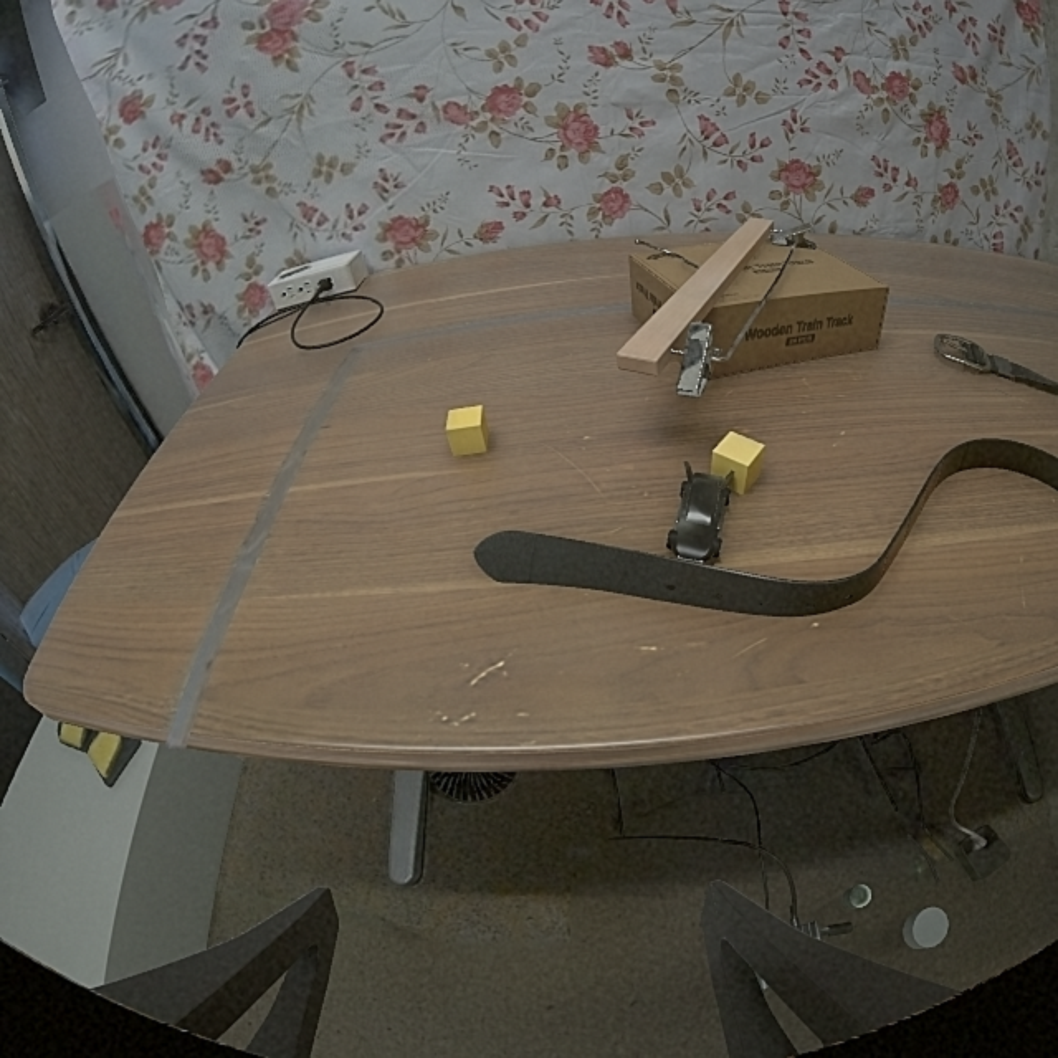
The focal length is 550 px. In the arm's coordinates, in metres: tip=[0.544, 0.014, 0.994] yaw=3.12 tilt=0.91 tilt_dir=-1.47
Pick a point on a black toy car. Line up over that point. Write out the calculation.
Black toy car: pixel (695, 519)
Where the gripper would land: (606, 942)
Gap right in the picture ≈ 0.086 m
Gap up in the picture ≈ 0.208 m
Picture right, in the arm's axes = (cos(yaw), sin(yaw)) = (cos(3.12), sin(3.12)) = (-1.000, 0.022)
Picture up, in the arm's axes = (-sin(yaw), cos(yaw)) = (-0.022, -1.000)
Move = gap right · picture right + gap up · picture up = 0.086 · (-1.000, 0.022) + 0.208 · (-0.022, -1.000) = (-0.091, -0.206) m
Goal = tip + move = (0.544, 0.014) + (-0.091, -0.206) = (0.453, -0.192) m
Length of the move = √((-0.091)² + (-0.206)²) = 0.225 m
Lined up before the move (within 0.02 m)? 0.225 ≥ 0.02, so no
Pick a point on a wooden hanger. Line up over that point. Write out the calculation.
Wooden hanger: pixel (673, 328)
Where the gripper would land: (606, 942)
Gap right in the picture ≈ 0.094 m
Gap up in the picture ≈ 0.320 m
Picture right, in the arm's axes = (cos(yaw), sin(yaw)) = (cos(3.12), sin(3.12)) = (-1.000, 0.022)
Picture up, in the arm's axes = (-sin(yaw), cos(yaw)) = (-0.022, -1.000)
Move = gap right · picture right + gap up · picture up = 0.094 · (-1.000, 0.022) + 0.320 · (-0.022, -1.000) = (-0.101, -0.318) m
Goal = tip + move = (0.544, 0.014) + (-0.101, -0.318) = (0.443, -0.304) m
Length of the move = √((-0.101)² + (-0.318)²) = 0.334 m
Lined up before the move (within 0.02 m)? 0.334 ≥ 0.02, so no
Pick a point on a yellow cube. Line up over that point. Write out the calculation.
Yellow cube: pixel (465, 437)
Where the gripper would land: (606, 942)
Gap right in the picture ≈ -0.058 m
Gap up in the picture ≈ 0.309 m
Picture right, in the arm's axes = (cos(yaw), sin(yaw)) = (cos(3.12), sin(3.12)) = (-1.000, 0.022)
Picture up, in the arm's axes = (-sin(yaw), cos(yaw)) = (-0.022, -1.000)
Move = gap right · picture right + gap up · picture up = -0.058 · (-1.000, 0.022) + 0.309 · (-0.022, -1.000) = (0.051, -0.310) m
Goal = tip + move = (0.544, 0.014) + (0.051, -0.310) = (0.595, -0.296) m
Length of the move = √(0.051² + (-0.310)²) = 0.314 m
Lined up before the move (within 0.02 m)? 0.314 ≥ 0.02, so no
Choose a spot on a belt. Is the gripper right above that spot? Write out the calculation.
Belt: pixel (569, 554)
Where the gripper would land: (606, 942)
Gap right in the picture ≈ 0.011 m, ignoring height (the point only appears left of the landing spot because of the viewpoint)
Gap up in the picture ≈ 0.192 m
Picture right, in the arm's axes = (cos(yaw), sin(yaw)) = (cos(3.12), sin(3.12)) = (-1.000, 0.022)
Picture up, in the arm's axes = (-sin(yaw), cos(yaw)) = (-0.022, -1.000)
Move = gap right · picture right + gap up · picture up = 0.011 · (-1.000, 0.022) + 0.192 · (-0.022, -1.000) = (-0.015, -0.192) m
Goal = tip + move = (0.544, 0.014) + (-0.015, -0.192) = (0.529, -0.178) m
Length of the move = √((-0.015)² + (-0.192)²) = 0.193 m
Lined up (within 0.02 m)? 0.193 ≥ 0.02, so no
